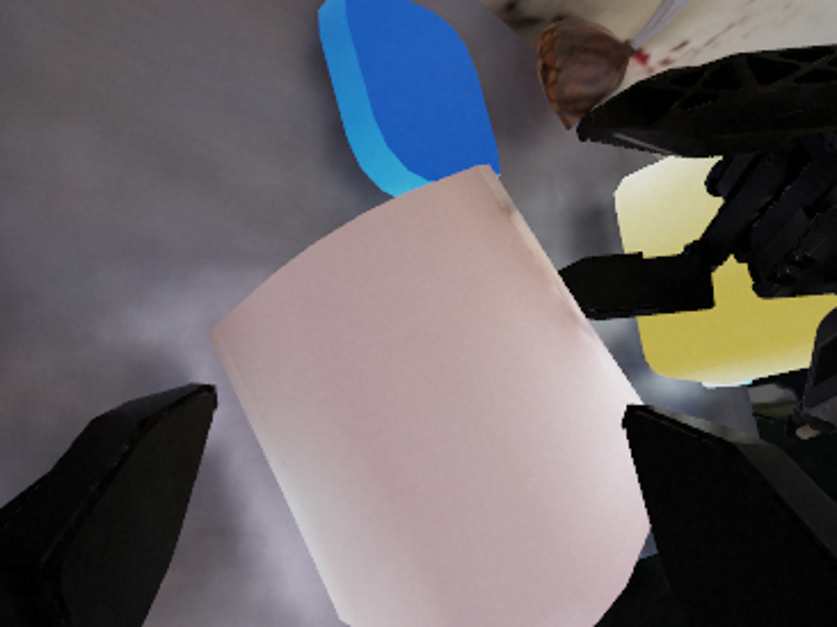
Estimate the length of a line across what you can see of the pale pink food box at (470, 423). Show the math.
Physical size: about 10.9 cm
Endpoints: (290, 508), (612, 358)
Apparent size = sqrt((612 - 290)^2 + (508 - 358)^2) = 355 px
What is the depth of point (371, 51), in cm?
26.3
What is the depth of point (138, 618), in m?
0.078
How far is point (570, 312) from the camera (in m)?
0.163
